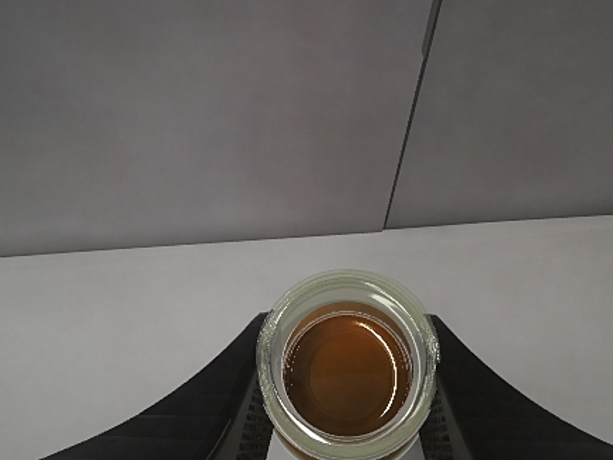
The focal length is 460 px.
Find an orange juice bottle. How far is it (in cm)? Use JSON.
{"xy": [353, 349], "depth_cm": 12.9}
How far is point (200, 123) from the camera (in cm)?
21.1
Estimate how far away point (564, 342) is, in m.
0.312
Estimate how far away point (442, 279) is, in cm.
33.0
